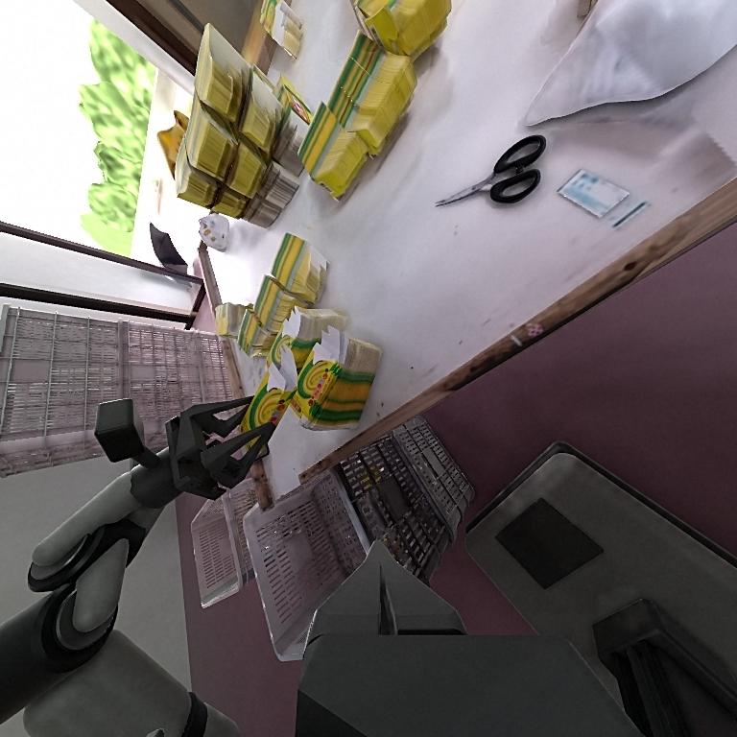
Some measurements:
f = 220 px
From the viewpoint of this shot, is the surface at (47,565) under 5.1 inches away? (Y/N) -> N
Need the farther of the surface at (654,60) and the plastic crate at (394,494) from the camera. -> the plastic crate at (394,494)
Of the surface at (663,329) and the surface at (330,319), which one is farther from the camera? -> the surface at (663,329)
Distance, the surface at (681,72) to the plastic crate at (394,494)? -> 30.8 inches
